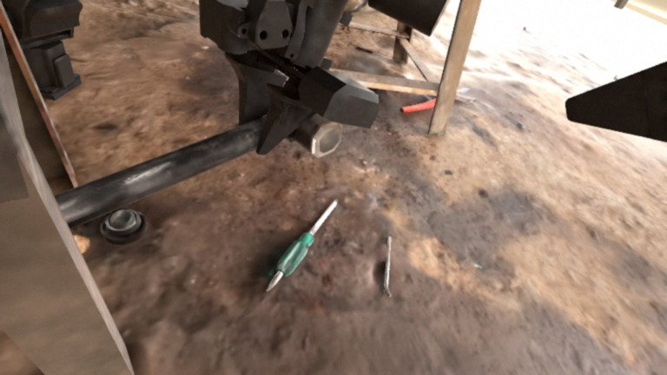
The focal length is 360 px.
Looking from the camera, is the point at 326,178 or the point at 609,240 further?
the point at 609,240

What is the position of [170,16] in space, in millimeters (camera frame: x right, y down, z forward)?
(-378, -399, 827)

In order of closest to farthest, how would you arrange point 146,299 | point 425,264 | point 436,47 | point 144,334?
point 144,334
point 146,299
point 425,264
point 436,47

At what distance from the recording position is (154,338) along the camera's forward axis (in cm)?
30.2

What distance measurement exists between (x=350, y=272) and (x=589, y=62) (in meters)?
1.52

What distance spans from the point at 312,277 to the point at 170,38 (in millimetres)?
606

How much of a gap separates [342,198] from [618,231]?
470mm

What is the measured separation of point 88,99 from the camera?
52.6 centimetres

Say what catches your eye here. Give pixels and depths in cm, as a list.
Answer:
- stand (461, 20): 56.3 cm
- green screwdriver (296, 250): 38.9 cm
- hammer (244, 136): 32.4 cm

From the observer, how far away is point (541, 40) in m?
1.51

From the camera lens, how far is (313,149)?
341 mm

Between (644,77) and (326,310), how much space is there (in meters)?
0.31

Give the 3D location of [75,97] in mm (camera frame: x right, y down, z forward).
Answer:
(-378, -132, 522)

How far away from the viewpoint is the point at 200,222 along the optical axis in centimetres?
40.7

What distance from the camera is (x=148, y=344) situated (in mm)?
296

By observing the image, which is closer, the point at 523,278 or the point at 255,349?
the point at 255,349

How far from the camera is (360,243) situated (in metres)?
0.44

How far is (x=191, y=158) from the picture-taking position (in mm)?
297
